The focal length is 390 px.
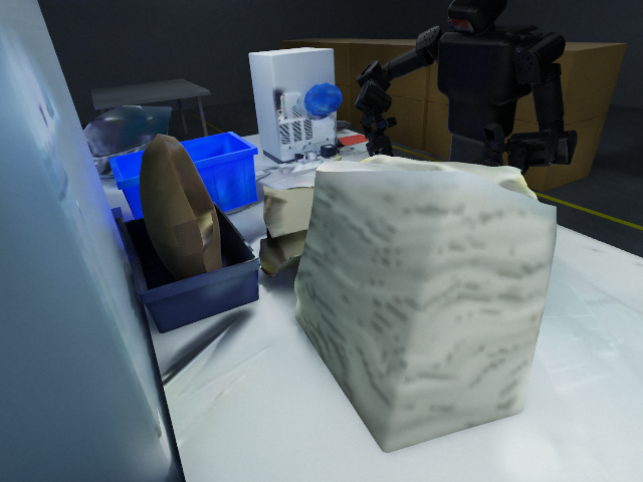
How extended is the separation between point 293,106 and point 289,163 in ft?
0.786

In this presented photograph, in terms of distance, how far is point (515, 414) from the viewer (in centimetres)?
64.9

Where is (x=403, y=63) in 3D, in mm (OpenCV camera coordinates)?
(350, -758, 1686)

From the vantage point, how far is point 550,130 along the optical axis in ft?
4.405

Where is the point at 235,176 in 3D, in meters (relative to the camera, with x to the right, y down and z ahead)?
(-0.305, -0.230, 1.401)

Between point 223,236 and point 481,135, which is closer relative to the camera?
point 223,236

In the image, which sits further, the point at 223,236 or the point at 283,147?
the point at 283,147

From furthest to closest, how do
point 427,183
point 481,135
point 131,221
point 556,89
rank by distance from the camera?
point 481,135, point 556,89, point 131,221, point 427,183

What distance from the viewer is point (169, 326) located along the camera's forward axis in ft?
2.859

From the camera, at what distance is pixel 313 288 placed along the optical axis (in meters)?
0.773

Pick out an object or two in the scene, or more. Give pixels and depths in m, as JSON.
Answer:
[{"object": "white machine housing", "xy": [284, 77], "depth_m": 1.630}]

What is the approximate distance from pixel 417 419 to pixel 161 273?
762 mm

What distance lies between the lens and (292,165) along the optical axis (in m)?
1.736

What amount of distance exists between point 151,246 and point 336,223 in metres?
0.706

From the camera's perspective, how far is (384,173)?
597mm

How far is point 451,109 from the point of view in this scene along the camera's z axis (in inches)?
61.84

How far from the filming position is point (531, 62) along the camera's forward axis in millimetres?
1219

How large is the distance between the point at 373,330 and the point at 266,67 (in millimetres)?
1353
